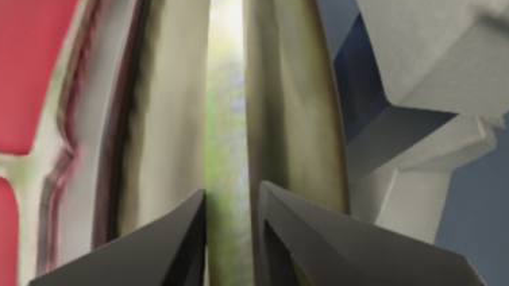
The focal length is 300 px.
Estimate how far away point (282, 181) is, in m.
0.150
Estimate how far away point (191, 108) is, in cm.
16.3
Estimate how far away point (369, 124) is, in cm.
30.3
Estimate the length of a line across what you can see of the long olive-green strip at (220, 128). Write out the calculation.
Physical size ≈ 1.5 cm
Edge pixels: (205, 129), (245, 128)
Size in the image = √((245 - 205)² + (129 - 128)²) = 40 px
